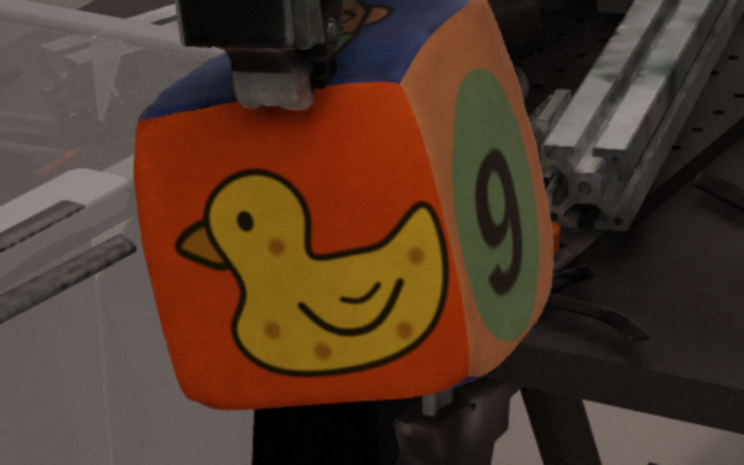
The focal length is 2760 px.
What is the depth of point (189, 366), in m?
0.684
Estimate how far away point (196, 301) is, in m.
0.678
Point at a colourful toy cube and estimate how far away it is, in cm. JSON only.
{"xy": [429, 218], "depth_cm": 65.0}
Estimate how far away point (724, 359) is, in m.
1.147
